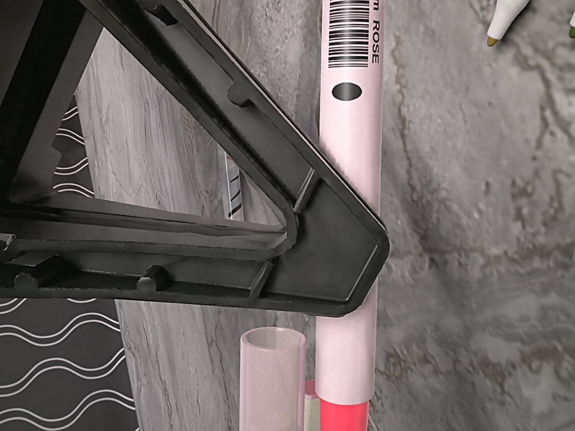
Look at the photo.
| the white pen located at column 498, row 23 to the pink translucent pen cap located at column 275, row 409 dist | 11.7 cm |
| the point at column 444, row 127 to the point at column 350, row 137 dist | 10.5 cm |
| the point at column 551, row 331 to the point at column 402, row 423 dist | 7.4 cm |
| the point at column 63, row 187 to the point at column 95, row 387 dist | 23.8 cm |
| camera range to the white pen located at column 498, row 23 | 15.0 cm |
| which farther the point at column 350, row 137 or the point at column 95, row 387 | The point at column 95, row 387 |
